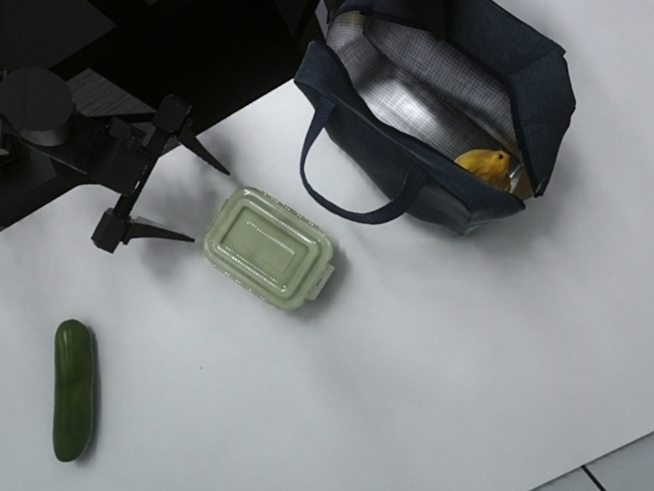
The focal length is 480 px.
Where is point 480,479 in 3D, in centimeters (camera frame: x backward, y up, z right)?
(-54.4, -26.9, 17.8)

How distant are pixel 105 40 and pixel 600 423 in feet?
2.581

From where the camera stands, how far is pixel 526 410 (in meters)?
0.539

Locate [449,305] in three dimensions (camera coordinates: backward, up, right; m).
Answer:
(-0.563, -0.071, 0.147)

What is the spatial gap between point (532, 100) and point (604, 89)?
0.201m

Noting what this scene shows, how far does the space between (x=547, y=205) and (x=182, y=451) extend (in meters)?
0.540

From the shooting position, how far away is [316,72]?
442 mm

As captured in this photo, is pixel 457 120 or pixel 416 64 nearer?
pixel 416 64

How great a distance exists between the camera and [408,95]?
0.582 meters

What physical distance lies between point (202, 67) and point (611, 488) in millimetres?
859

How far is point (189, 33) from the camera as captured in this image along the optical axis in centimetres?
77.6

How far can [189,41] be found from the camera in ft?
2.599

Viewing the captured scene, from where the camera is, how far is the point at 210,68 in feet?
2.898

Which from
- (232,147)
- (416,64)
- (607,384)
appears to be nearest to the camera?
(416,64)

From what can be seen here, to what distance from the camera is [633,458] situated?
1.628 ft

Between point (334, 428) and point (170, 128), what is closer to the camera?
point (170, 128)

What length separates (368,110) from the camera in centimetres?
46.0

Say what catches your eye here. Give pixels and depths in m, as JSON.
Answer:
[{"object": "green cucumber", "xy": [77, 426], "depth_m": 0.608}, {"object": "dark blue lunch bag", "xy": [466, 78], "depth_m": 0.456}]
